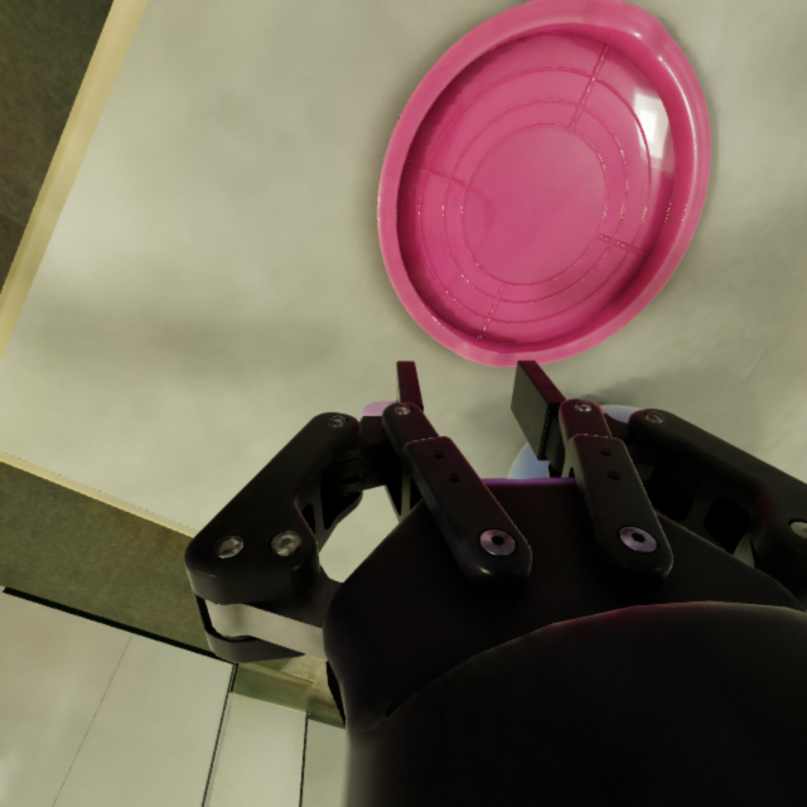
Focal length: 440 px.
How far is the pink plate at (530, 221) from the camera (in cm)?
23.3
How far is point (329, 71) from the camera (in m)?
0.208
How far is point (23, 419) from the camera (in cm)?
27.9
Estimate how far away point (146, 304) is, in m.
0.252
